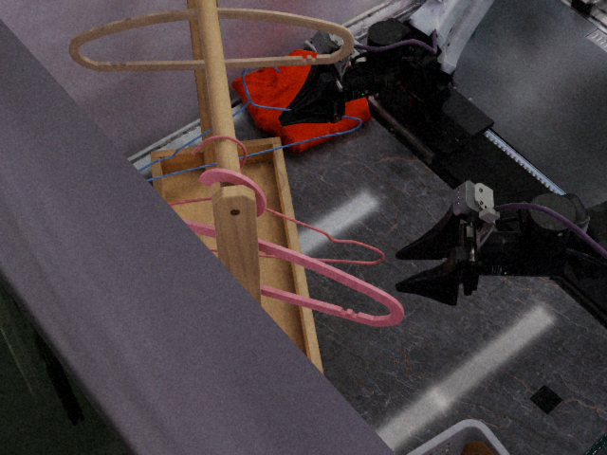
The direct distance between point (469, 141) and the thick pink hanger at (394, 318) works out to 0.7 m.
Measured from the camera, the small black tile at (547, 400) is 1.6 m away.
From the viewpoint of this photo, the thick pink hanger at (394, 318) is 1.2 m away.
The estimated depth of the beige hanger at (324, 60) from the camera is 1.5 m.
